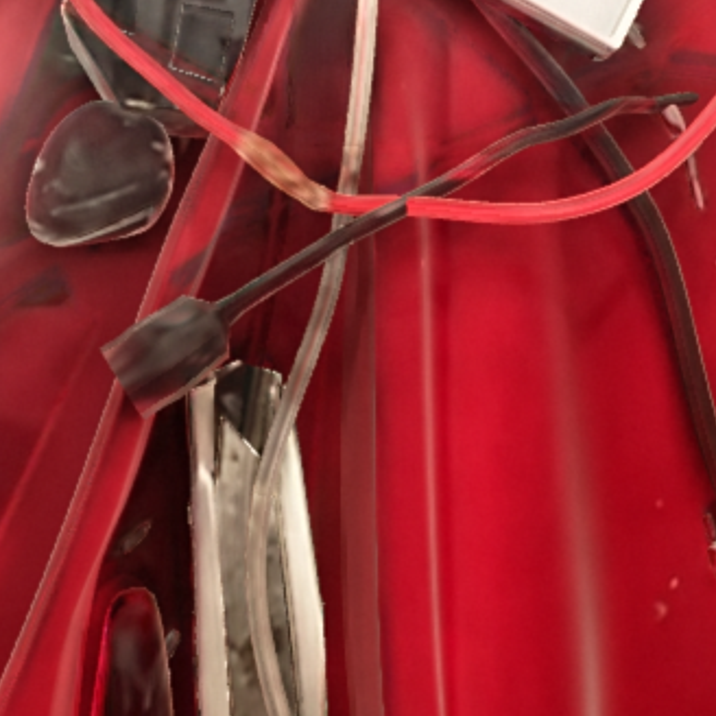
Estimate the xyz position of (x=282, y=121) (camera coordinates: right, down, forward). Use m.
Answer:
(-0.016, -0.049, 0.180)

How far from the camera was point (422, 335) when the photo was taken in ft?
0.500

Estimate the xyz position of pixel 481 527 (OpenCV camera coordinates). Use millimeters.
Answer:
(19, 26, 155)

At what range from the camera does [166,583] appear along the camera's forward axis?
17.3cm

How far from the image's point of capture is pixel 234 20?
0.161 meters

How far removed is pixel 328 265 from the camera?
16.0 centimetres

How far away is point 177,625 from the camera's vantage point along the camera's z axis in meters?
0.174

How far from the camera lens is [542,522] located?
0.157 m

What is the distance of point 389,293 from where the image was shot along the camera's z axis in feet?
0.498

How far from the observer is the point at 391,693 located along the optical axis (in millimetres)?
134

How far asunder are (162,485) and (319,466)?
0.030m

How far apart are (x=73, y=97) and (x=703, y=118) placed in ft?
0.384

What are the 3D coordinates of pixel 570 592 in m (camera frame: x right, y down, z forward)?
(0.034, 0.037, 0.160)

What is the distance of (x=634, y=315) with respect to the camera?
0.640 ft

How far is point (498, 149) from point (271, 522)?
7.7 cm
